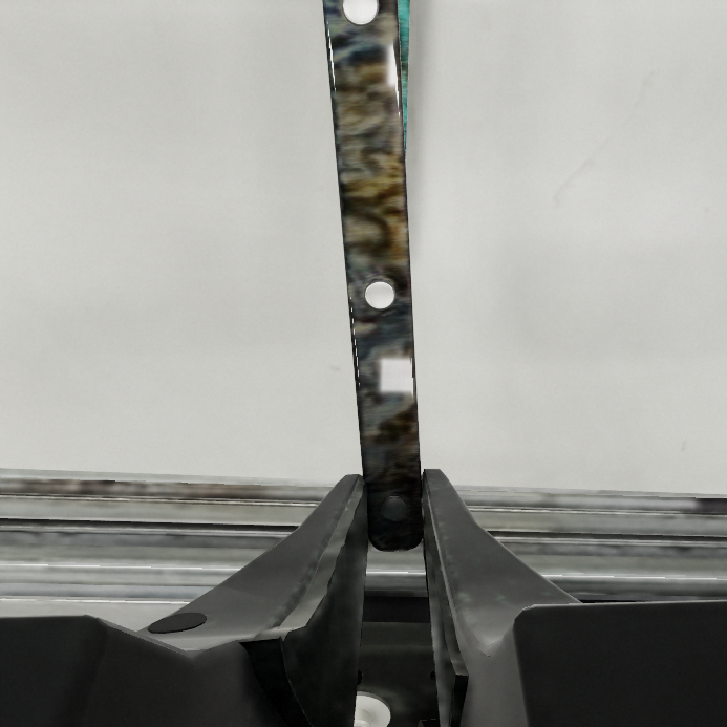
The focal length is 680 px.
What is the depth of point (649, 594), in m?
0.262
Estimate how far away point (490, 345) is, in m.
0.207
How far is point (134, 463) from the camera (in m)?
0.225
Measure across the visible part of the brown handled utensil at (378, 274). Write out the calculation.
Real size ≈ 1.2 cm
Edge pixels: (346, 276), (411, 273)
Size in pixels = √((411 − 346)² + (276 − 273)²) = 65 px
